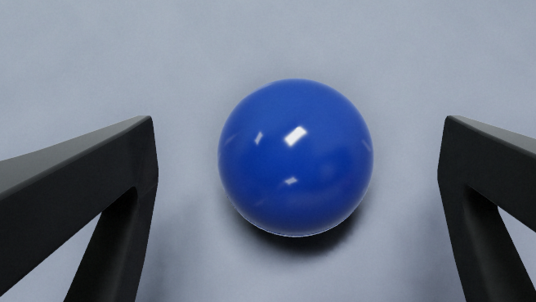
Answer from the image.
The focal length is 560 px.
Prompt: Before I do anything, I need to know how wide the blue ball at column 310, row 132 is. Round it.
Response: approximately 3 centimeters

